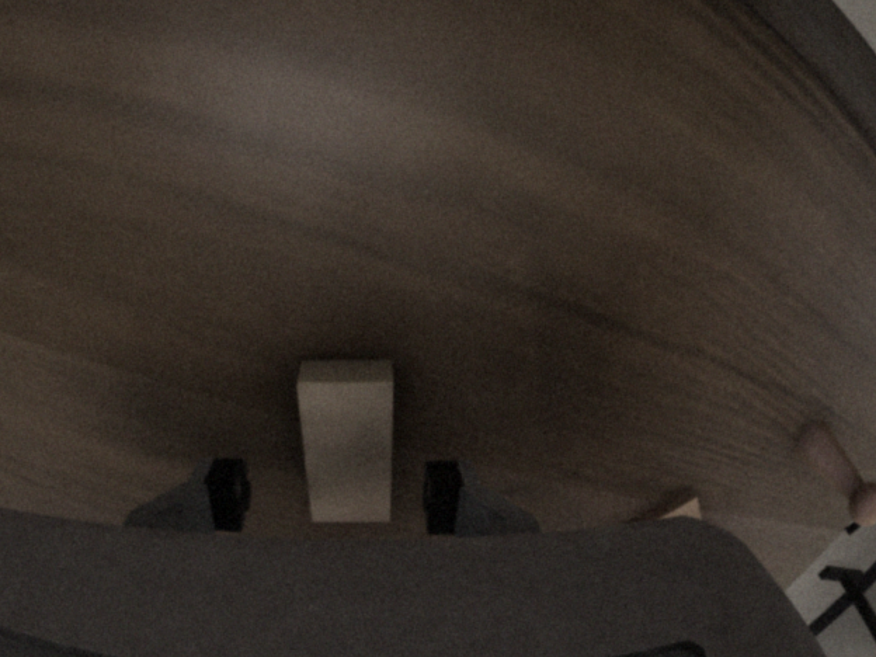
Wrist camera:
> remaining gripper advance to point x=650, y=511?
I'd say 2.6 cm.
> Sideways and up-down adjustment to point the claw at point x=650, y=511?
Approximately 14.0 cm to the right and 4.5 cm down.
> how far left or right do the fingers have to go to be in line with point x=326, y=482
Probably 0.4 cm to the left.
